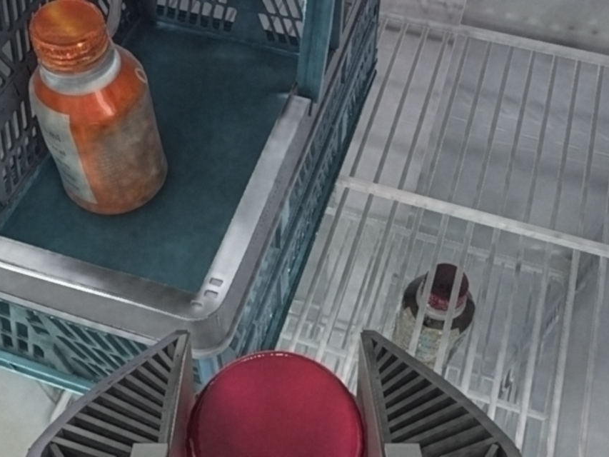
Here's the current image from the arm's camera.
Q: Where along the depth axis is the spot at (x=448, y=359), counting from the camera? Tell me briefly.
A: In camera coordinates, the spot at (x=448, y=359) has a depth of 67.8 cm.
Q: Where along the depth axis is the spot at (x=210, y=47), counting from the camera? Tell me briefly.
A: In camera coordinates, the spot at (x=210, y=47) has a depth of 53.7 cm.
Q: Where along the depth axis is the spot at (x=135, y=411), counting from the camera? Tell me briefly.
A: In camera coordinates, the spot at (x=135, y=411) has a depth of 13.5 cm.
